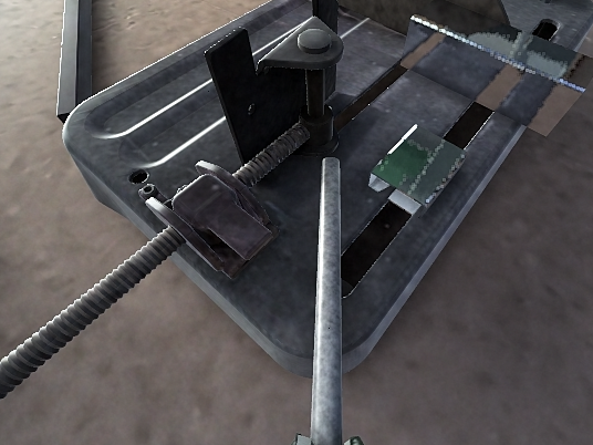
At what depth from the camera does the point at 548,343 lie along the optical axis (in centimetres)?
20.1

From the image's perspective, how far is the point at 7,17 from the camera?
1.471 feet

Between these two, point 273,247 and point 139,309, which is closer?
point 273,247

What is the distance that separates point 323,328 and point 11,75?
461 millimetres

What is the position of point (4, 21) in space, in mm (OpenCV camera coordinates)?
(-361, -255, 443)

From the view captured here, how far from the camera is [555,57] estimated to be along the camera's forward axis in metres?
0.184

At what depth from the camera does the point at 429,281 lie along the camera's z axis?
230 millimetres

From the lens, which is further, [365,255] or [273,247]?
[365,255]

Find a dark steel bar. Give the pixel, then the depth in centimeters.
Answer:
[72,44], 36.7 centimeters

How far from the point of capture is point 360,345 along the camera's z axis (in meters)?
0.153

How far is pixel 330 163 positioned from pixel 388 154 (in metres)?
0.040

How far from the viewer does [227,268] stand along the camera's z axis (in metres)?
0.168

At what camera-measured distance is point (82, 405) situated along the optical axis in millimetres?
215

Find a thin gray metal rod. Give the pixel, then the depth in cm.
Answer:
[321,418], 10.1 cm

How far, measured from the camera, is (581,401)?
18.4cm

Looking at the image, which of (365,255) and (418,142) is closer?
(418,142)

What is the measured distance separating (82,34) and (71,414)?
38.6 cm

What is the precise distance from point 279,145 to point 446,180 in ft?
0.321

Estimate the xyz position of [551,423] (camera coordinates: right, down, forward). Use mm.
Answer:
(157, 123, 181)
